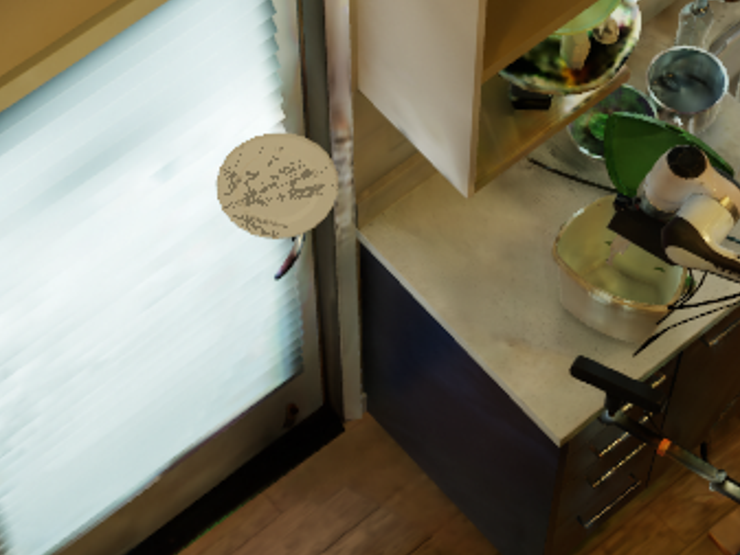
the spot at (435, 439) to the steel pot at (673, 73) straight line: 1.02 m
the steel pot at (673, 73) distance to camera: 4.80 m
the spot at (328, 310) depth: 4.96 m
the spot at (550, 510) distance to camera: 4.79 m
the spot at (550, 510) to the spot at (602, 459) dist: 0.16 m
